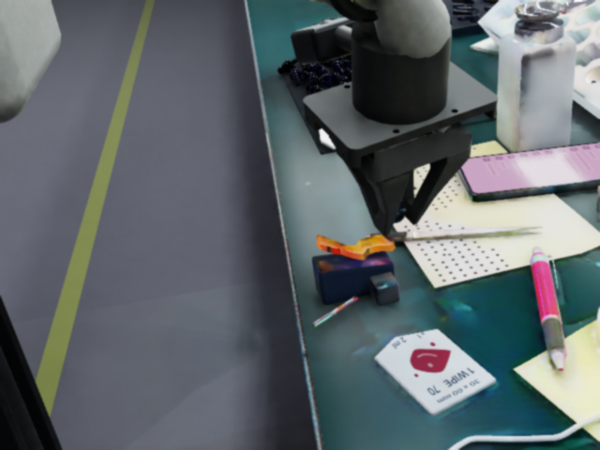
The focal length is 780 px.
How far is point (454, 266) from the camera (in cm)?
59.9
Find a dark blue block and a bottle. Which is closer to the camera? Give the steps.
Dark blue block: at (352, 277), depth ≈ 57.4 cm
Bottle: at (525, 89), depth ≈ 70.8 cm
Compare the depths: 57.4 < 70.8
Closer: dark blue block
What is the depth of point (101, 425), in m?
1.58
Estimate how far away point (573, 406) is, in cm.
46.0
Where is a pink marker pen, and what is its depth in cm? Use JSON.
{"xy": [548, 303], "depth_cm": 52.7}
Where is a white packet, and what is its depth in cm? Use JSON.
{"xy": [425, 354], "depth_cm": 51.6}
